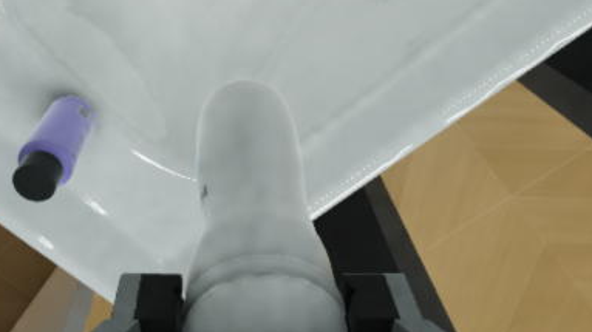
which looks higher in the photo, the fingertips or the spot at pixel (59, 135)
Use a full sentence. The spot at pixel (59, 135) is higher in the photo.
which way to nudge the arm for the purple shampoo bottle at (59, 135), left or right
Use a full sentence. The lateral correction needed for the purple shampoo bottle at (59, 135) is to the left.
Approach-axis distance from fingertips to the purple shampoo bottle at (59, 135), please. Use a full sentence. The approach depth from the fingertips to the purple shampoo bottle at (59, 135) is about 26.6 centimetres.
